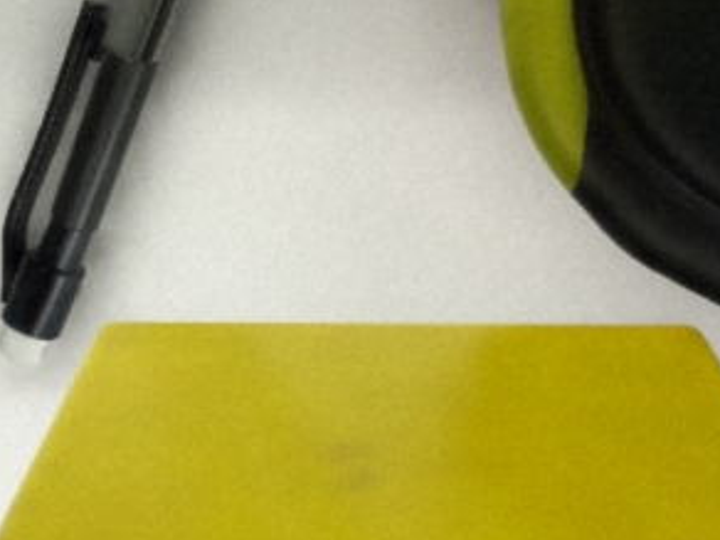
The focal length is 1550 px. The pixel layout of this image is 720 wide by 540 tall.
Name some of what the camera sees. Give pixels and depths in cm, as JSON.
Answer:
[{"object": "pen", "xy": [53, 277], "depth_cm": 19.9}]

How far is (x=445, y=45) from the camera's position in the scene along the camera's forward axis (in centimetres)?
19.8

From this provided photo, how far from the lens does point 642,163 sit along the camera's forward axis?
15.0 centimetres

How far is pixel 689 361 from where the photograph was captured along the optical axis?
117 mm

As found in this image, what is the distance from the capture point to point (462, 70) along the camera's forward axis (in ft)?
0.653

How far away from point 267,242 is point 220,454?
10.7cm

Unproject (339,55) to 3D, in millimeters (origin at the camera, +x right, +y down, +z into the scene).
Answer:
(-3, -27, 199)

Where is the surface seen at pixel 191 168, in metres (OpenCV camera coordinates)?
(-0.022, -0.013, 0.203)

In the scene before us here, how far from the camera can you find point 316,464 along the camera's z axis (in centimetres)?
9.9

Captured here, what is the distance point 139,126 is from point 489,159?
0.150 ft

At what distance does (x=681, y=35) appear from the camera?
14.4 cm

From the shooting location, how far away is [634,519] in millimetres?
91

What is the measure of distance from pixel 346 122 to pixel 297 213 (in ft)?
0.045

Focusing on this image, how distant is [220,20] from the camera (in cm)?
19.7
